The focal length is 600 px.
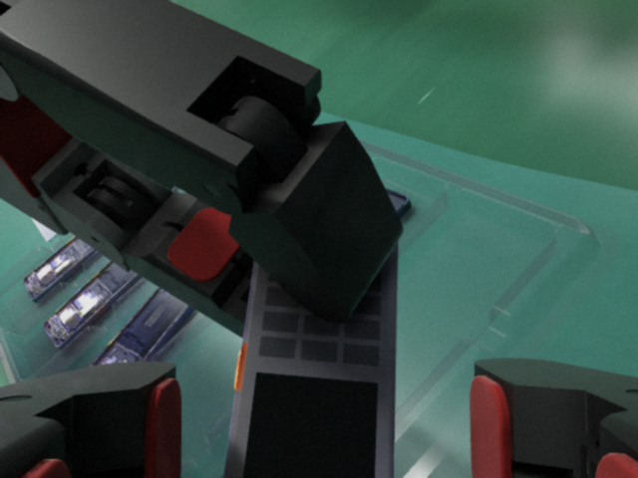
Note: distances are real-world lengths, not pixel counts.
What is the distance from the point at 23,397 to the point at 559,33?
0.567m

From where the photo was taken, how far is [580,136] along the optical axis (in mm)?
457

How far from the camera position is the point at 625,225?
37.8 centimetres

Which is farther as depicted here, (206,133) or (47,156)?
(47,156)

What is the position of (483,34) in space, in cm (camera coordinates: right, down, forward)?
(16.8, -20.9, 61.4)

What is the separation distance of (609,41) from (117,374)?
51.5 centimetres

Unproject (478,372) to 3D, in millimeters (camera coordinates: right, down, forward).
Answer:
(45, 38, 168)

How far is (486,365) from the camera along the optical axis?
0.169m

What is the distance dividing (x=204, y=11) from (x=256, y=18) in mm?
182

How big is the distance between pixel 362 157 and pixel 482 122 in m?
0.369

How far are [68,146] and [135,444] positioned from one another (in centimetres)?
18.7

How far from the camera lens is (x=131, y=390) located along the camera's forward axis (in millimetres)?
137

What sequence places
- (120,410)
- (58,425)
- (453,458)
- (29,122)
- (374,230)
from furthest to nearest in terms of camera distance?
(453,458)
(29,122)
(374,230)
(120,410)
(58,425)

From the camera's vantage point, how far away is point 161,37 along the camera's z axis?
0.562ft

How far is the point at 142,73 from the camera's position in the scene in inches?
6.48

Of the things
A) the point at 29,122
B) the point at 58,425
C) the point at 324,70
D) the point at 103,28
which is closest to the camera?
the point at 58,425

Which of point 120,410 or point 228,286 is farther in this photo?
point 228,286

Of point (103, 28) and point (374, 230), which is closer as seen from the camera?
point (103, 28)

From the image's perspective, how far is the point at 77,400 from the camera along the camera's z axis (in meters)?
0.132

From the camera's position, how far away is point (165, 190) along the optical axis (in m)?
0.303

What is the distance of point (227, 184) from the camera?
0.522 ft

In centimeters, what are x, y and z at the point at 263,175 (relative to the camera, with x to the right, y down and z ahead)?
(-1.6, -1.8, 17.4)

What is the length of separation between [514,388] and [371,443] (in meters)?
0.064
